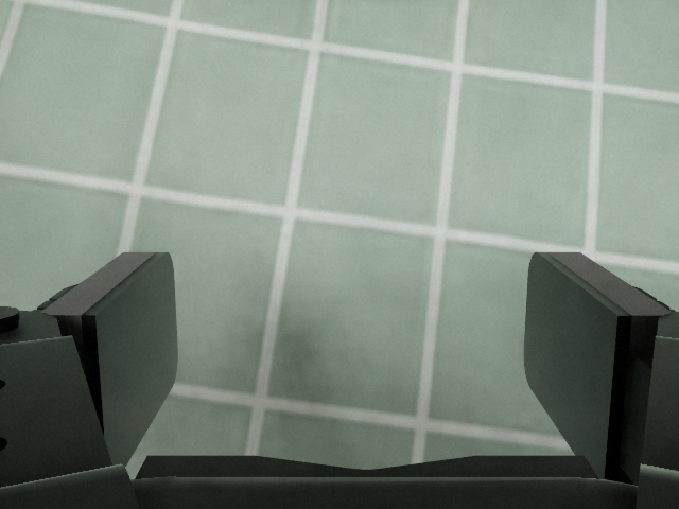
farthest of the point at (436,427) and the point at (406,496): point at (436,427)
the point at (396,89) depth (millimeters): 201
the point at (470,44) distance to camera (millimeters): 206
the point at (199,15) camera distance (millimeters): 203
the point at (231,414) camera depth (millimeters): 177
